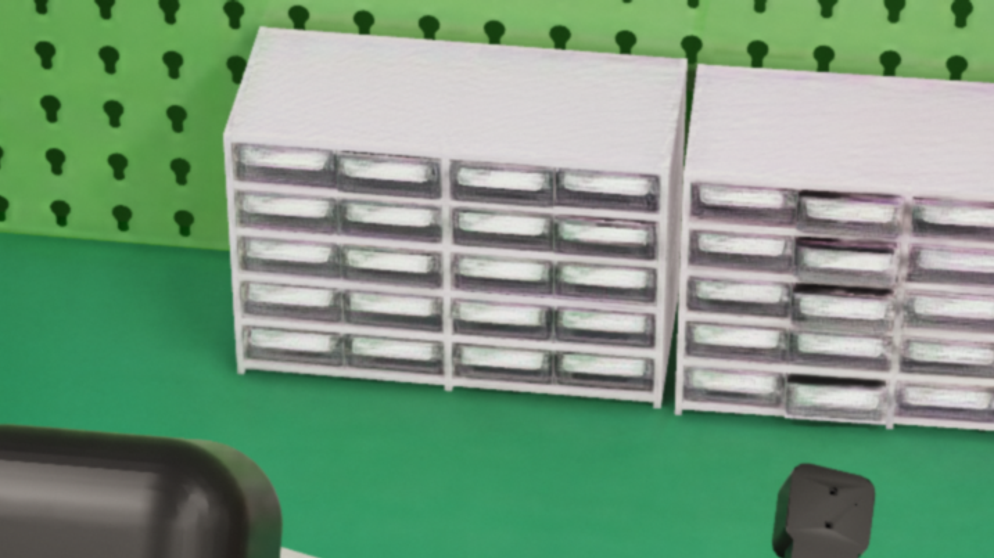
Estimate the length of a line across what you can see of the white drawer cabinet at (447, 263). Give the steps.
Real span ≈ 26.0 cm
Opposite edges: (438, 384), (464, 43)
Span in the image = √((464 − 438)² + (384 − 43)²) = 342 px
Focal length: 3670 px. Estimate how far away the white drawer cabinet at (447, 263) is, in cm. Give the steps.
Distance from the camera = focal length × real span ÷ span in the image = 3670 × 26.0 ÷ 342 = 279.0 cm
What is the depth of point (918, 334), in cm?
272.4
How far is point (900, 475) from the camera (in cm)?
273.9
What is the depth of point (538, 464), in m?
2.740
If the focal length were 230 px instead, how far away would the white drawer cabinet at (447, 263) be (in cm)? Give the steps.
Distance from the camera = focal length × real span ÷ span in the image = 230 × 26.0 ÷ 342 = 17.5 cm
